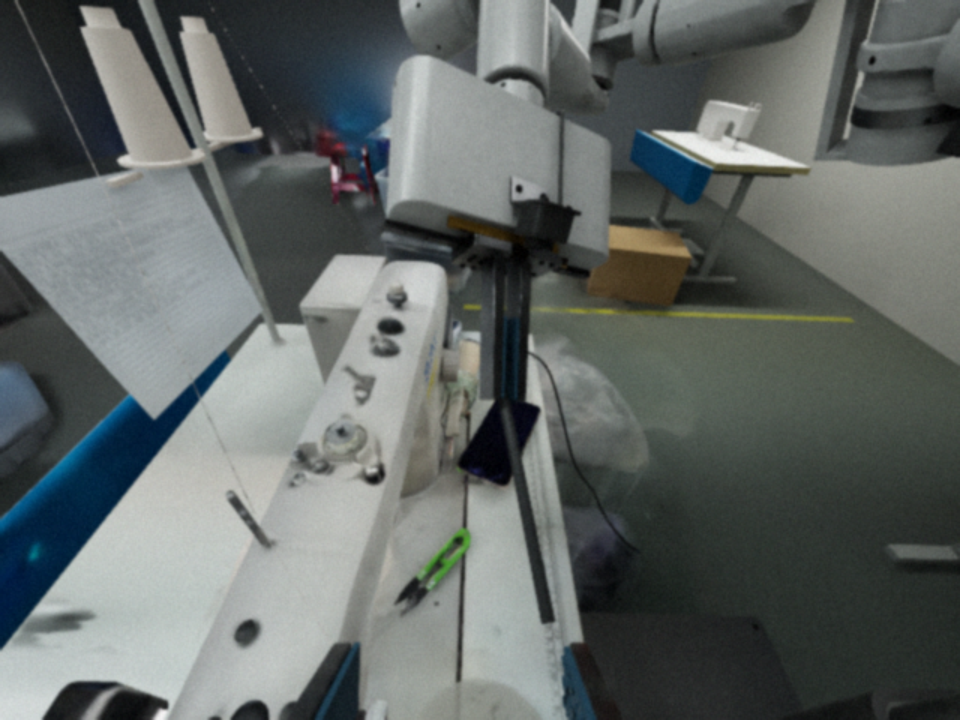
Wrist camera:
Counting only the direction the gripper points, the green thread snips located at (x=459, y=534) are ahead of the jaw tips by 327 millimeters.
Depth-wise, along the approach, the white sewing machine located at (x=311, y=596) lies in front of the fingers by 80 millimeters.
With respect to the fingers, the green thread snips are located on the left.
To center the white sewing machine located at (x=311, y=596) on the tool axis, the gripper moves 83 millimeters left and 15 millimeters down.
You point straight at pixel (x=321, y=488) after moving 98 millimeters left and 31 millimeters up.
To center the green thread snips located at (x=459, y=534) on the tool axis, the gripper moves 17 millimeters left and 66 millimeters down.
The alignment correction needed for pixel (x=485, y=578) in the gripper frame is 12 millimeters right and 103 millimeters down.
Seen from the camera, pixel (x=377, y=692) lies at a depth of 335 millimeters.
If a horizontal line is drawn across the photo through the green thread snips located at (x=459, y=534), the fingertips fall below it.
